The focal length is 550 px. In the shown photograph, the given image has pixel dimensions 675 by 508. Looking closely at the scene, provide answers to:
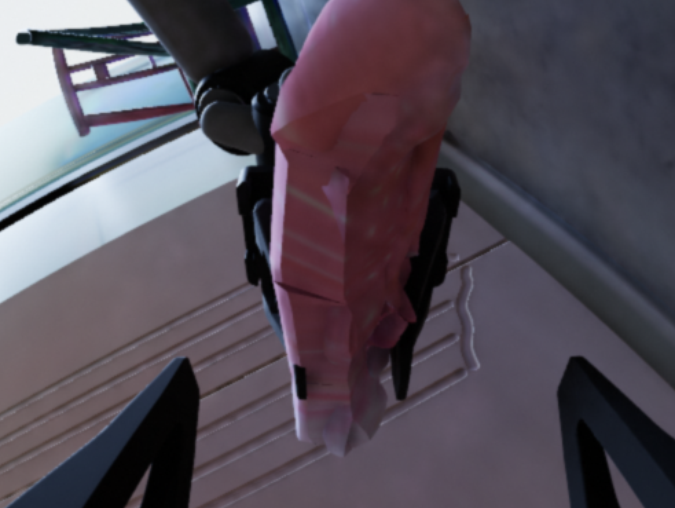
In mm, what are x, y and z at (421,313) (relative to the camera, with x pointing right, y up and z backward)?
(39, -27, -250)

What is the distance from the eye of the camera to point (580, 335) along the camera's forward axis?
1.804 ft

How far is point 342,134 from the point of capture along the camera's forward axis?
0.124 metres

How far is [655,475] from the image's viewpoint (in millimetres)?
76

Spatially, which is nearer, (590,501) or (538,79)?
(590,501)

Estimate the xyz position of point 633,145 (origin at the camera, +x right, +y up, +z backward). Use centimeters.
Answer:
(32.6, 12.8, -54.3)

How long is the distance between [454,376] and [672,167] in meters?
0.326

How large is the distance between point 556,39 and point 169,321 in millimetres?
601

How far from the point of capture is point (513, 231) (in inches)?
28.95

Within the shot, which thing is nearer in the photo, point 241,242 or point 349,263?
point 349,263

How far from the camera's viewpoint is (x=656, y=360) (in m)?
0.536

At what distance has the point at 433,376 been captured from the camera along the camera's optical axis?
55.4 centimetres

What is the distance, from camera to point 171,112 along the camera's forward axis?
5.259 feet

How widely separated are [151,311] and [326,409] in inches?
22.38

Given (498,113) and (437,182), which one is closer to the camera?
(437,182)

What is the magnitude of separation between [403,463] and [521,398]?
0.136 m

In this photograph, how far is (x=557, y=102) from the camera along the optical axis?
2.088ft
